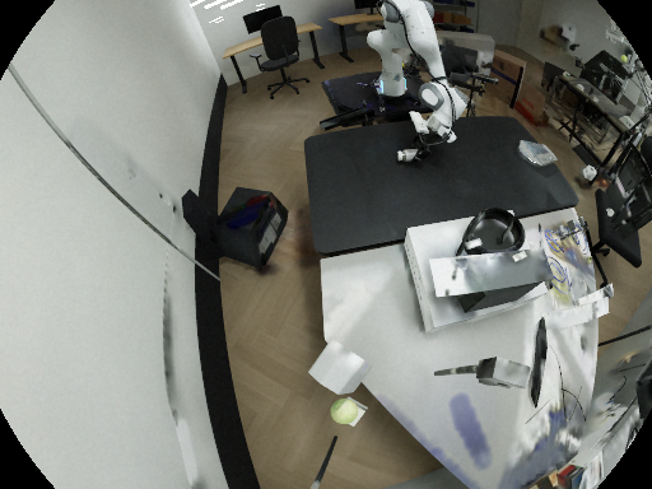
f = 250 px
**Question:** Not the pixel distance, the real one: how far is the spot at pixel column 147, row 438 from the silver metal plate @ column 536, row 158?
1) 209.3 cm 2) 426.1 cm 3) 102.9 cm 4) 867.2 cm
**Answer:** 1

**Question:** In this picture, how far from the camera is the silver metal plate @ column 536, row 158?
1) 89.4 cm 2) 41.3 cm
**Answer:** 1

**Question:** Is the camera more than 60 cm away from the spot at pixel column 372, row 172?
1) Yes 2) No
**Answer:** 1

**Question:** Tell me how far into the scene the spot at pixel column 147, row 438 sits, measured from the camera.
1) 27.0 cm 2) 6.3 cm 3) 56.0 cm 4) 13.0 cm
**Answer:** 3

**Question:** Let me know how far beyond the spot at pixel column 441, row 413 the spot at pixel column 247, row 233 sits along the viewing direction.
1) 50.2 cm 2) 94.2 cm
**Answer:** 2

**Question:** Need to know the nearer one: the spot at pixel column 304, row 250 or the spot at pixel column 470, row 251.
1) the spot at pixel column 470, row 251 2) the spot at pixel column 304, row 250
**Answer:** 1

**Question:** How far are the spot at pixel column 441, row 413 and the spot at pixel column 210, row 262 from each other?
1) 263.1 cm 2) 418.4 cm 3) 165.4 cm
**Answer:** 3

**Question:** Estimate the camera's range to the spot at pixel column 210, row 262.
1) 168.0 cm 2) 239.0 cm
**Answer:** 1

